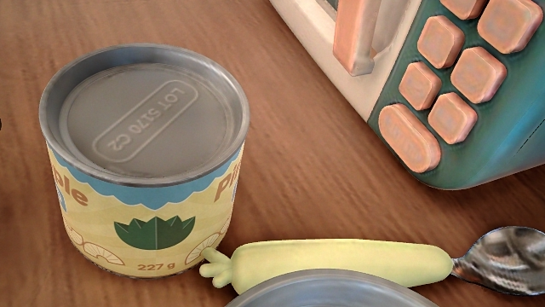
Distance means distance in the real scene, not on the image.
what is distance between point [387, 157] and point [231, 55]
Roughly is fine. About 11 cm.
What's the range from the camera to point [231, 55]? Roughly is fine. About 27 cm.
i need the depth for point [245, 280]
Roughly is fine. About 17 cm.
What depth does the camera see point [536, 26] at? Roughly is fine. About 15 cm.
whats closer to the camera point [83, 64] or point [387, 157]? Point [83, 64].
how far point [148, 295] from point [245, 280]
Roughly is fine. About 4 cm.
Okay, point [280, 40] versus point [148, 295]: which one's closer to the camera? Point [148, 295].
